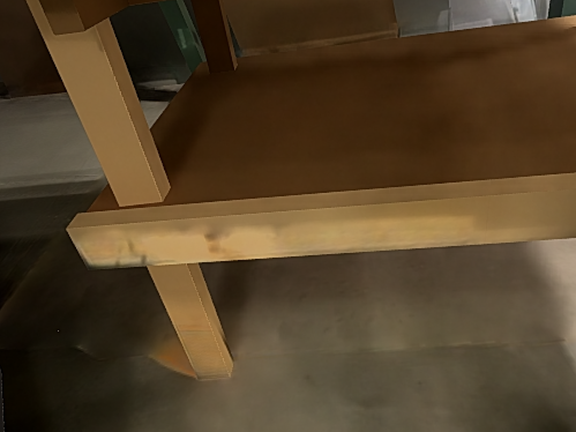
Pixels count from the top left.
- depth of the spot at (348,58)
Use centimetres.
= 114.0
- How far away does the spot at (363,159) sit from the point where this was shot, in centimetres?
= 72.8
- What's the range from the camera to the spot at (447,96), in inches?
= 34.1
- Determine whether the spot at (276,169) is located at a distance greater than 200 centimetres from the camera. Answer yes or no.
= No.
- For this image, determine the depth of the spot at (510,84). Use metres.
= 0.864
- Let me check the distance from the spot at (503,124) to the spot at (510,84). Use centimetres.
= 17.9
